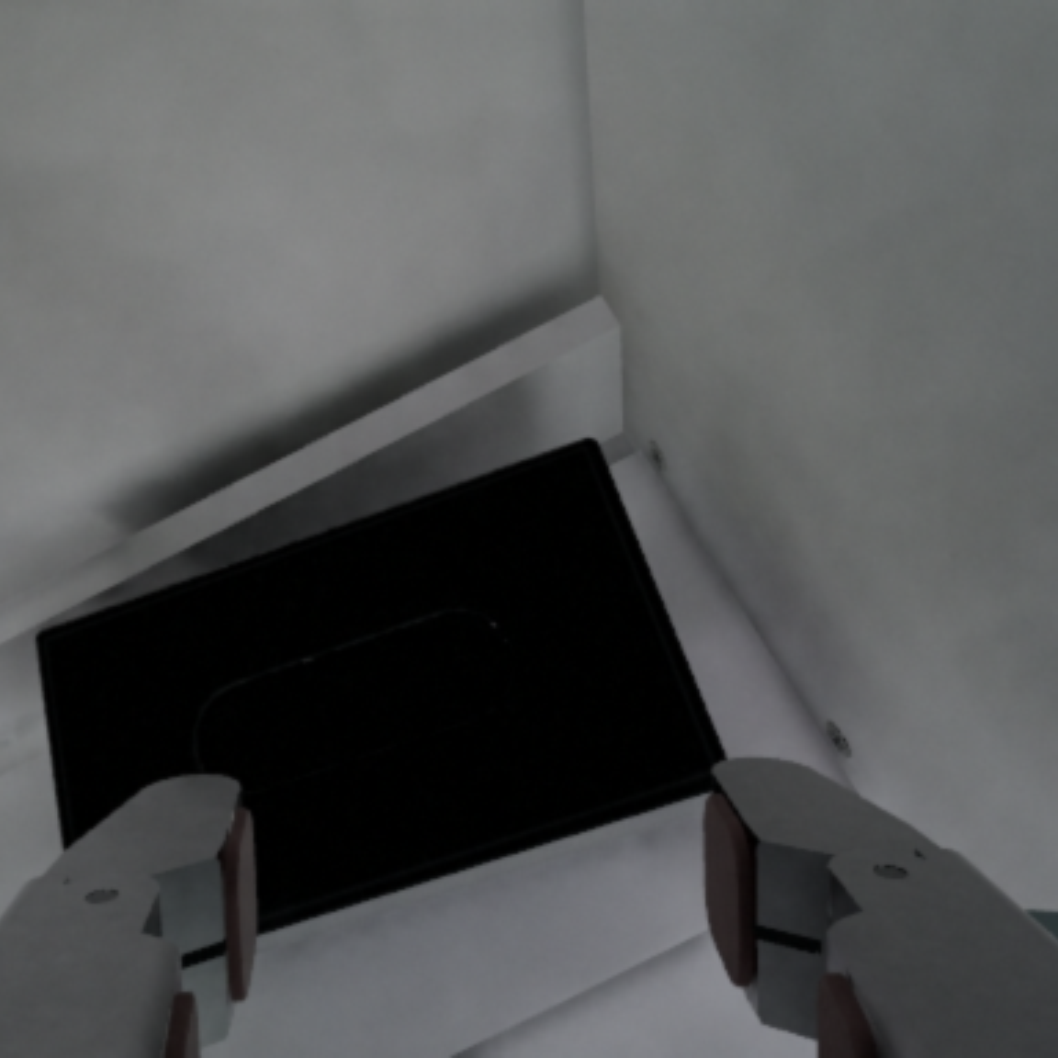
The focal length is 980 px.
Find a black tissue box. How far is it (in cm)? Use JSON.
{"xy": [417, 698], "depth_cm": 40.3}
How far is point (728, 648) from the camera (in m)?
0.389
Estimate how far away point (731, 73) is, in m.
0.195
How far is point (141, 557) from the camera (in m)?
0.370
